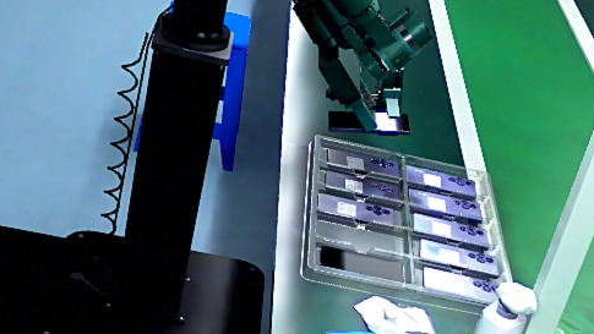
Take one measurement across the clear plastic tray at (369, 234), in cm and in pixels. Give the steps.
True size ≈ 42.6 cm
Edge pixels: (304, 206), (505, 246)
Apparent size = √((505 - 304)² + (246 - 206)²) = 205 px
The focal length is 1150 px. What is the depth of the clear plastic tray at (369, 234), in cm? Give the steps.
Distance from the camera = focal length × true size / apparent size = 1150 × 42.6 / 205 = 239.0 cm
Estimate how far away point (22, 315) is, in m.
3.045
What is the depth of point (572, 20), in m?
3.927
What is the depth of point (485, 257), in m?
2.369
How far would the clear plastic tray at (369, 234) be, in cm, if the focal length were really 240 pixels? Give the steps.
Distance from the camera = focal length × true size / apparent size = 240 × 42.6 / 205 = 49.9 cm
